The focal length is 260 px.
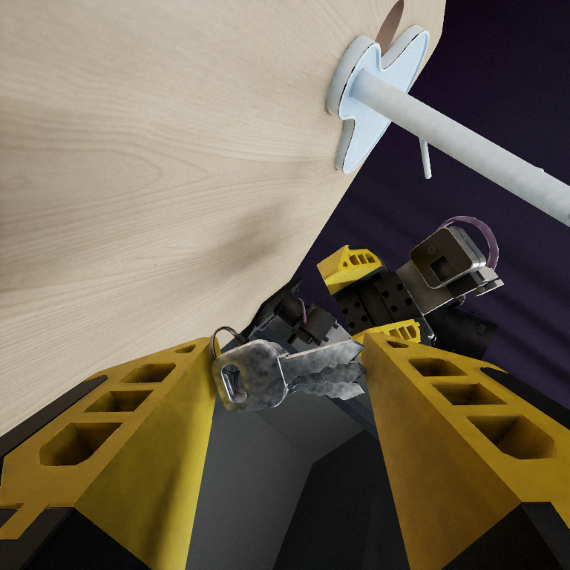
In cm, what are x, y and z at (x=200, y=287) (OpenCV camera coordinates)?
(-8.5, 0.3, 25.8)

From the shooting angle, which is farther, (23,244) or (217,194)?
(217,194)

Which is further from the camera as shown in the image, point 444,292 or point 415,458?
point 444,292

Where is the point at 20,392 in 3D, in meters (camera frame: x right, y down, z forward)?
(-0.154, 0.063, 0.149)

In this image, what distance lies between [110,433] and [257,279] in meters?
0.361

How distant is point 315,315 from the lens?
602 millimetres

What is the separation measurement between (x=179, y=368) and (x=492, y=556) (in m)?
0.071

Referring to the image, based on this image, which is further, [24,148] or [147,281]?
[147,281]

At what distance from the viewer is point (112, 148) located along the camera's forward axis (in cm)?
10.5

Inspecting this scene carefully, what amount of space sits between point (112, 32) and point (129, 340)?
194 mm

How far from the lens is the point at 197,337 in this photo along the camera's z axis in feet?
1.154

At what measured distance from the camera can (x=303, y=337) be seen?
0.595m

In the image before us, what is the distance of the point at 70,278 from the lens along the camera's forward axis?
127 millimetres

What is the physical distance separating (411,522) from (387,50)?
367 mm

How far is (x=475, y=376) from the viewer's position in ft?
0.204

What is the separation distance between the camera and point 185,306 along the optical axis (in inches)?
10.12

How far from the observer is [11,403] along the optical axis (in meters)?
0.148
